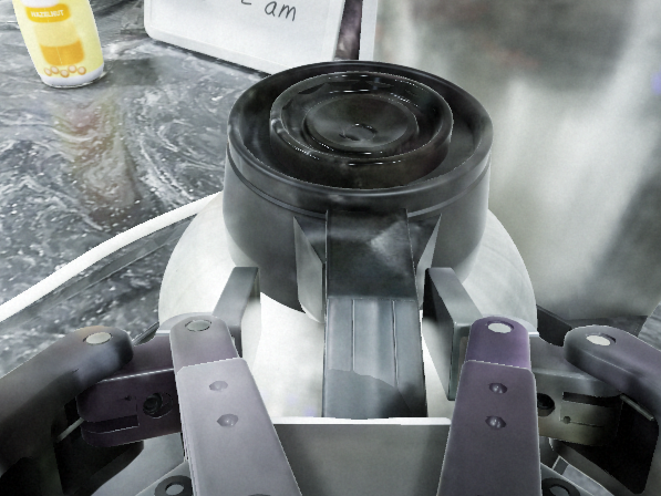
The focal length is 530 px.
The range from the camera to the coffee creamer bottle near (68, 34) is 0.546 m.
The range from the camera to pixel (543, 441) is 0.278 m.
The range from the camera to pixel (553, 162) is 0.254 m.
